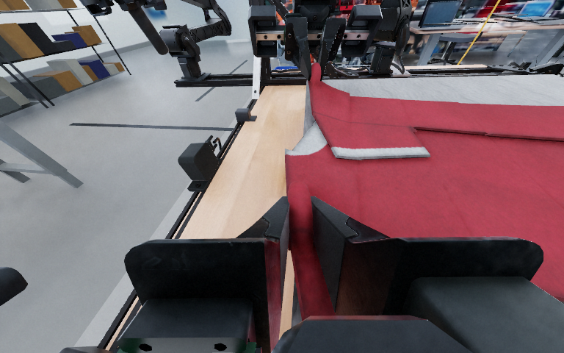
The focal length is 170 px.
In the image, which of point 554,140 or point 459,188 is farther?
point 554,140

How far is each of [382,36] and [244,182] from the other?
0.534 meters

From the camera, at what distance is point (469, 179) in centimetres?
14.6

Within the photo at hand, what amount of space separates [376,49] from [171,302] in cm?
67.2

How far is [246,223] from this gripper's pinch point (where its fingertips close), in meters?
0.131

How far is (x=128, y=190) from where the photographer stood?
1421mm

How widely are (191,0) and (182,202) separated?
1183mm

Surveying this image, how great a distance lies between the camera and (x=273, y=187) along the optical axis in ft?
0.847

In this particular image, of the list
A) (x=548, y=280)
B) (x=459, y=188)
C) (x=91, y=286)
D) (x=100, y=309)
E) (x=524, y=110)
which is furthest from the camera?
(x=91, y=286)

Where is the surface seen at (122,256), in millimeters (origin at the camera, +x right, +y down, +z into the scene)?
(-986, 492, 1035)

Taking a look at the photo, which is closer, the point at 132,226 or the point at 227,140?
the point at 227,140

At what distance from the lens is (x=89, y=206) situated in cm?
132.8

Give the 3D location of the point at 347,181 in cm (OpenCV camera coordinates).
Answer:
(5.7, 0.4, 14.6)

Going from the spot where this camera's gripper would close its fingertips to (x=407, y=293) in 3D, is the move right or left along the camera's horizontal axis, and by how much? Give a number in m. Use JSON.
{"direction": "right", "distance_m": 0.017}

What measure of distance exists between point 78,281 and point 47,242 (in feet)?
1.613

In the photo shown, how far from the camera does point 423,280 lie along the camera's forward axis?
0.034 m

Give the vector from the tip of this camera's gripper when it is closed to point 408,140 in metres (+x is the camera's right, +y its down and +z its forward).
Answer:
(0.128, -0.058, 0.075)

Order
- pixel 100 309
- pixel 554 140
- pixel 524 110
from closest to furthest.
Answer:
pixel 554 140 → pixel 524 110 → pixel 100 309

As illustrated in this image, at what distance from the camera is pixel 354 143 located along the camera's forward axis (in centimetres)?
18.3

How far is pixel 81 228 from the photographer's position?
1191mm

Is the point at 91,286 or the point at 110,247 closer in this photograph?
the point at 91,286

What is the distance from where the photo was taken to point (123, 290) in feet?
2.973

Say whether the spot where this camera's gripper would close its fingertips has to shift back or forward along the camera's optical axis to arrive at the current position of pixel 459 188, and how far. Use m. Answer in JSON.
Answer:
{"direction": "forward", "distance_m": 0.032}

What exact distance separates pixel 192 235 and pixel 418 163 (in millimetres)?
265

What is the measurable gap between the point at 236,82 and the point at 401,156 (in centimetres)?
58.5

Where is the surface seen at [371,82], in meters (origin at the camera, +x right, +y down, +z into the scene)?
(0.176, -0.185, 0.331)

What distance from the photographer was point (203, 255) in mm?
33
